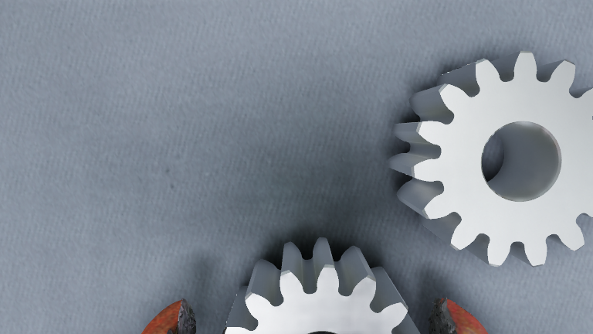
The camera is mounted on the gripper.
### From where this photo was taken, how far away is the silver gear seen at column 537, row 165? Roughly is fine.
I'd say 0.10 m.

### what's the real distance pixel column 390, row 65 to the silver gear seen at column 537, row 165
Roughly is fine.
Looks like 0.04 m.

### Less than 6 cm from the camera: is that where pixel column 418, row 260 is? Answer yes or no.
no

